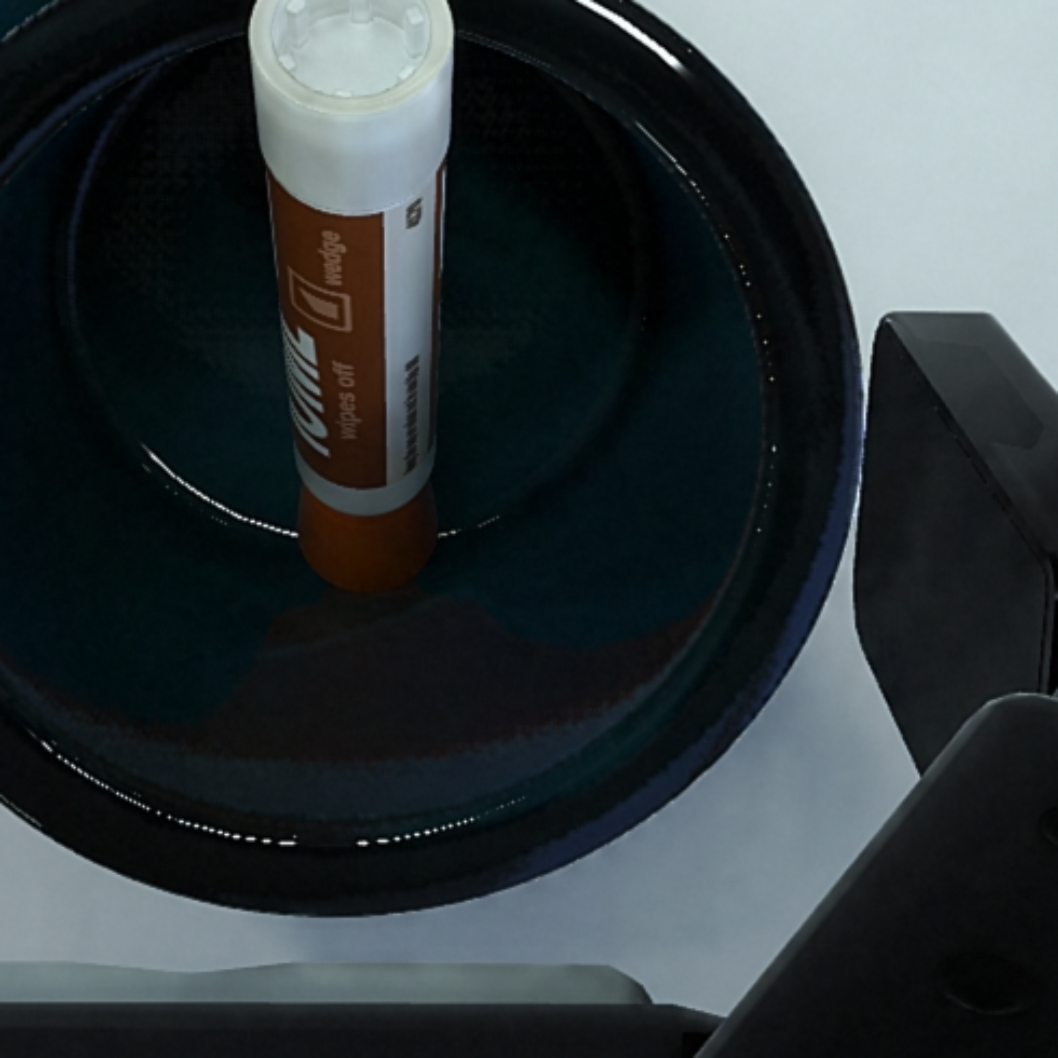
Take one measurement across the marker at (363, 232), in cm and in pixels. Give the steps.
Actual size ≈ 1.7 cm
Edge pixels: (272, 232), (442, 232)
Size in the image = 442 - 272 = 170 px
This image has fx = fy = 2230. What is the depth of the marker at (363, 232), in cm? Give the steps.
Depth = focal length · actual size / size in the image = 2230 · 1.7 / 170 = 22.3 cm
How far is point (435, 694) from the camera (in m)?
0.260
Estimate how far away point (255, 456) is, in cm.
30.3
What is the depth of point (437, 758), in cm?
24.4
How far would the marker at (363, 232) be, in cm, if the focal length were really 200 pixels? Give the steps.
Depth = focal length · actual size / size in the image = 200 · 1.7 / 170 = 2.0 cm
